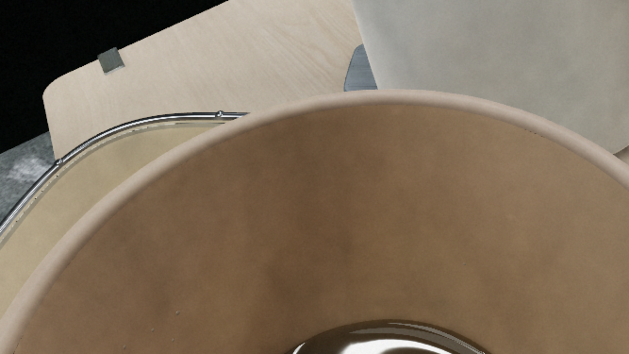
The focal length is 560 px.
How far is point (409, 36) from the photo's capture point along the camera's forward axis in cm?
29.6

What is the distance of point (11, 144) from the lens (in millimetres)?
1769

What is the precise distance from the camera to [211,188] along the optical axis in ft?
0.25

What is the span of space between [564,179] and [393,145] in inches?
0.94

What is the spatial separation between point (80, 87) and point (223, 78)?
0.15 m

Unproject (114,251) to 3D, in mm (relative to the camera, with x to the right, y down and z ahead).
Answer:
(-23, 9, 68)

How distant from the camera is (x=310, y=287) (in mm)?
98

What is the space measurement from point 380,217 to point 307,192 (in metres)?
0.01

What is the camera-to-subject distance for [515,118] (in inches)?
2.72

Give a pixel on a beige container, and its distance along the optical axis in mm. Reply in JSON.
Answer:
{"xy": [1, 244], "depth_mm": 239}

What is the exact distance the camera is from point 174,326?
8.0cm

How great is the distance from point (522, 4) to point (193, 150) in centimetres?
23.5

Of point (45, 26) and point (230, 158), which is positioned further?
point (45, 26)

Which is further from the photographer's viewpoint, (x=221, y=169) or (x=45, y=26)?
(x=45, y=26)

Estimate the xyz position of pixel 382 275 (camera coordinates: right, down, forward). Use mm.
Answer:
(12, 18, 98)

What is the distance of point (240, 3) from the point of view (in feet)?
2.00

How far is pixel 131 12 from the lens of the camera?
1.67 metres

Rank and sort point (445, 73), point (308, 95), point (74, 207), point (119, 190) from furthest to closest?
point (308, 95) > point (445, 73) > point (74, 207) > point (119, 190)
